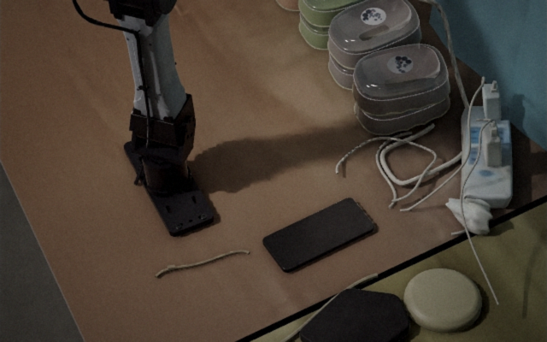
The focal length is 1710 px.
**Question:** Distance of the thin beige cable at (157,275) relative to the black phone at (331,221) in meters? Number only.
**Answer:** 0.26

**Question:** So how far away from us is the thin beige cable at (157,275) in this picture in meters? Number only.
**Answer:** 2.40

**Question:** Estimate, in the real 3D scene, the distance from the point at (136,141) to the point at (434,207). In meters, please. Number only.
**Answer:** 0.44

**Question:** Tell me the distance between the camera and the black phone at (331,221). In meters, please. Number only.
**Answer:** 2.43

